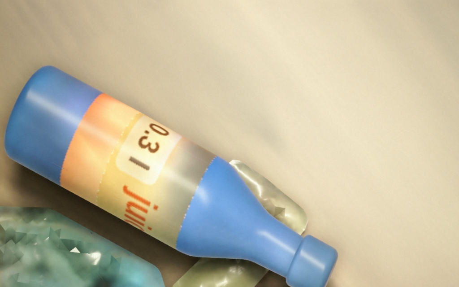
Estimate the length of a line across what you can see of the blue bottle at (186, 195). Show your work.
True size ≈ 11.8 cm
Edge pixels: (15, 102), (331, 275)
Size in pixels = √((331 − 15)² + (275 − 102)²) = 360 px
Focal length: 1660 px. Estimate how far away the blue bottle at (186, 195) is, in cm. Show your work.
Distance from the camera = focal length × true size / size in pixels = 1660 × 11.8 / 360 = 54.4 cm
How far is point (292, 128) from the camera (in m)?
0.579
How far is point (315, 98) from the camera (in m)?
0.581
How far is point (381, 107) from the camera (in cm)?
58.1
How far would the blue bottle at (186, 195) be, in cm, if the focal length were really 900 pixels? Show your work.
Distance from the camera = focal length × true size / size in pixels = 900 × 11.8 / 360 = 29.5 cm
